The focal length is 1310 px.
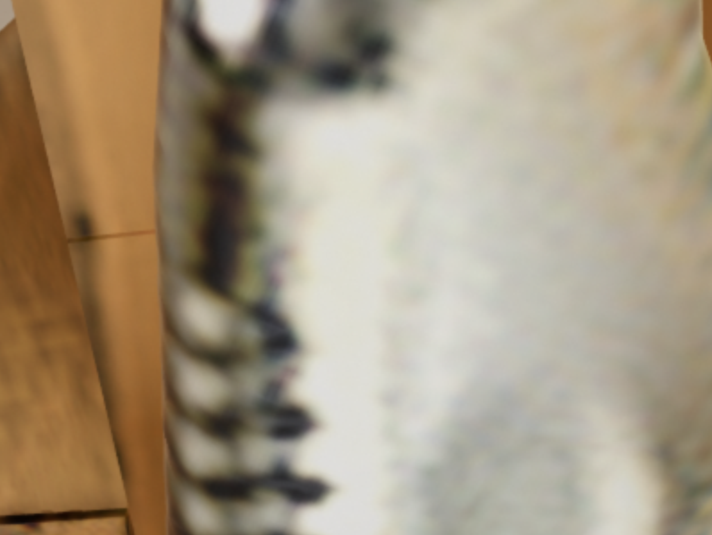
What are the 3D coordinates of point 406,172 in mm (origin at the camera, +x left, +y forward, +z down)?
(-3, 66, -5)

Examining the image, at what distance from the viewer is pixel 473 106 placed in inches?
2.52

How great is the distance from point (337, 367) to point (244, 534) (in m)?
0.014

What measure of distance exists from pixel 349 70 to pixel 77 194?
72 mm

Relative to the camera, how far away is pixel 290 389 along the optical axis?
7.4 cm

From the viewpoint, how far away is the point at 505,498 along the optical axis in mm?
79

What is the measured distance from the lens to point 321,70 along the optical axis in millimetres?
63

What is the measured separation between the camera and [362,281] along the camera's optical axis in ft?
0.227

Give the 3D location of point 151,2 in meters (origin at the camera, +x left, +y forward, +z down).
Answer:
(0.019, 0.122, -0.024)

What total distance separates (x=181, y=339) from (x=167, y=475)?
0.013m

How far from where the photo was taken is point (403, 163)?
6.6 cm

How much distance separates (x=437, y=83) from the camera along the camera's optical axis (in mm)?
63

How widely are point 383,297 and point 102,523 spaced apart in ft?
0.650

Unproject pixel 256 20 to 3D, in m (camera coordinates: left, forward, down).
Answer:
(0.005, 0.062, -0.012)

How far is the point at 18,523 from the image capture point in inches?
10.01

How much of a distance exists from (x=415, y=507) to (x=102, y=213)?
0.209ft

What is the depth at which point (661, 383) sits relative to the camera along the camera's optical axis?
2.86 inches
